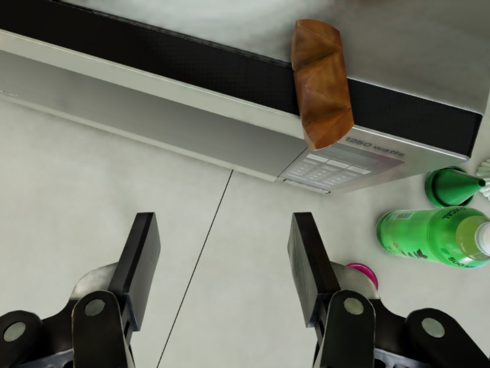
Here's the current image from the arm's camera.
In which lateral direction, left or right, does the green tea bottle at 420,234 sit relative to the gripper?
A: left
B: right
B
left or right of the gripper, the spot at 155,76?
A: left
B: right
A
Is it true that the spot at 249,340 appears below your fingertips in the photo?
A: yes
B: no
A
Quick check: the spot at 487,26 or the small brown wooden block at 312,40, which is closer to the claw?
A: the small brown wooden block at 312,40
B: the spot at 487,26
A
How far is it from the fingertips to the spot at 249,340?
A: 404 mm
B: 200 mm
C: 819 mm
A
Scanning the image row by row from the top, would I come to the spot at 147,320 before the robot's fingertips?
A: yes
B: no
B
